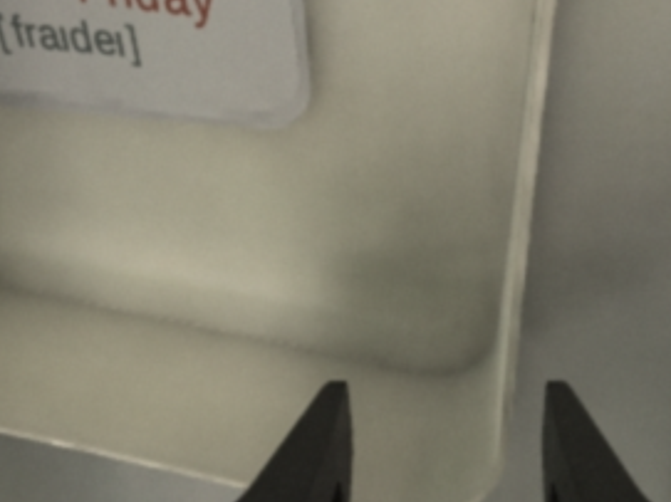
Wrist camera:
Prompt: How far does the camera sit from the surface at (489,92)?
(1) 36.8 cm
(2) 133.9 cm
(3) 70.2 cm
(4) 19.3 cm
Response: 4

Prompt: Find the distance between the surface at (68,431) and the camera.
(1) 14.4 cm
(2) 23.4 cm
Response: 2

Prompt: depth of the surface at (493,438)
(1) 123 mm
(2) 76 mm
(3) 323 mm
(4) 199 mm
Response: 4

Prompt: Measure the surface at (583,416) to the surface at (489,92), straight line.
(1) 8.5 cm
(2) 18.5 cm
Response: 1

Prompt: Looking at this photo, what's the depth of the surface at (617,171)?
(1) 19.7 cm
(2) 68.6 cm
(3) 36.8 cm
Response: 1

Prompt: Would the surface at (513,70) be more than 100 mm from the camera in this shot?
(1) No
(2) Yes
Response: 2

